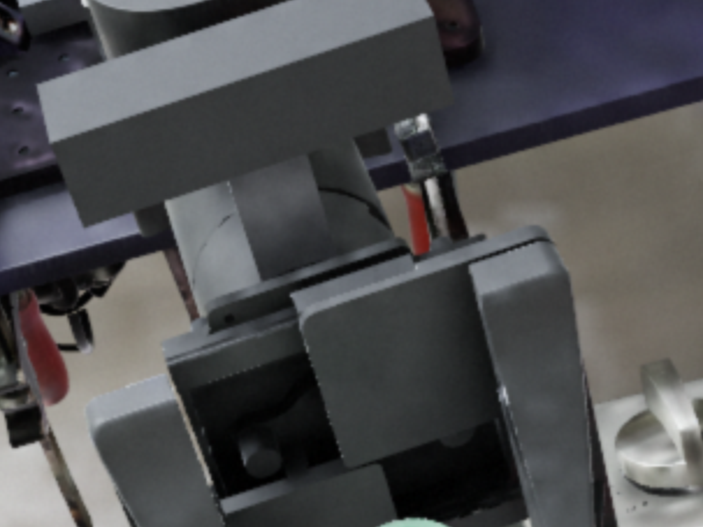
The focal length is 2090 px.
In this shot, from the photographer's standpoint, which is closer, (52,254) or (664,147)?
(52,254)

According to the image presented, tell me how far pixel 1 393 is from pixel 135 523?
0.488 meters

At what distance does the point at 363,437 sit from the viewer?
498 millimetres

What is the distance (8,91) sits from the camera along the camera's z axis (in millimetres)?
977

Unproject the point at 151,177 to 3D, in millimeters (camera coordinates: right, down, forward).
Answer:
(-45, -20, 474)

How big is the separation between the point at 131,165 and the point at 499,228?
1.625m

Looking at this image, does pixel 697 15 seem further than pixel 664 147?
No

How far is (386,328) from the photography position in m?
0.480

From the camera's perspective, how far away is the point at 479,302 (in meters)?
0.476

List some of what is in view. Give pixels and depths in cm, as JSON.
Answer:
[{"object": "stove knob", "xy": [687, 426], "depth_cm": 79.6}]

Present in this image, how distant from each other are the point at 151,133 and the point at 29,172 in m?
0.489

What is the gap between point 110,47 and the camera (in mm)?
525

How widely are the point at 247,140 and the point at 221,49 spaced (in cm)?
2.1

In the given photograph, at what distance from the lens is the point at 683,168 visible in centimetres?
209.1

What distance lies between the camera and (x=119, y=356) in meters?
2.067

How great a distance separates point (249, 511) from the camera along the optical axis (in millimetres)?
504

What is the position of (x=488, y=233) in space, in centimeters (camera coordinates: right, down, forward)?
(13.6, -3.0, 208.3)
